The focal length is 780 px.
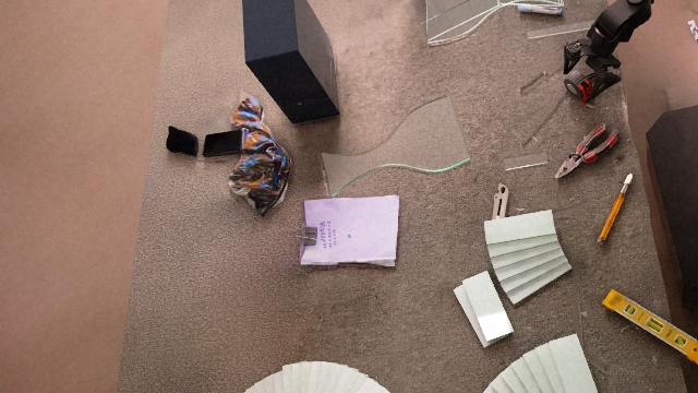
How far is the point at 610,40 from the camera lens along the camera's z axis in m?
1.767

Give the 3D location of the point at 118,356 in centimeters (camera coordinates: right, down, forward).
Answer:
(-87.0, 60.3, 294.6)

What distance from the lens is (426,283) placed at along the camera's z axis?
72.44 inches

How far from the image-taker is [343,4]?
232.8cm

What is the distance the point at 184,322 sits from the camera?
2.023 m

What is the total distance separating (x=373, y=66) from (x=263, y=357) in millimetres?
854

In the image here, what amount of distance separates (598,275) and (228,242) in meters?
0.948

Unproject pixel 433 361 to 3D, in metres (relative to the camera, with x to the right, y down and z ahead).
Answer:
(0.190, 0.371, 1.751)

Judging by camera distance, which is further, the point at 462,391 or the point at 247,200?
the point at 247,200

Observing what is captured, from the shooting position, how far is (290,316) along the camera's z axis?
1.926 metres

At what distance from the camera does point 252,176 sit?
2115mm

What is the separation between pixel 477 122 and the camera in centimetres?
198.8

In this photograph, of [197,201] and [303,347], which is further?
[197,201]

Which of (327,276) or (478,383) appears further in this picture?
(327,276)

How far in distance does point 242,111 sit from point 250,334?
0.667 meters

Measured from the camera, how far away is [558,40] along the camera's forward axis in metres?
2.012

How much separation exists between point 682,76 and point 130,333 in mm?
1972

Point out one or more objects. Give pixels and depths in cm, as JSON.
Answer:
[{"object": "black box", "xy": [308, 76], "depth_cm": 198.9}, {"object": "orange glass cutter", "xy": [629, 176], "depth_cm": 177.4}, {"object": "patterned cloth", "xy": [257, 162], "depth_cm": 213.7}, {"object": "curved clear glass plate", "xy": [422, 144], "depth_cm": 200.8}]
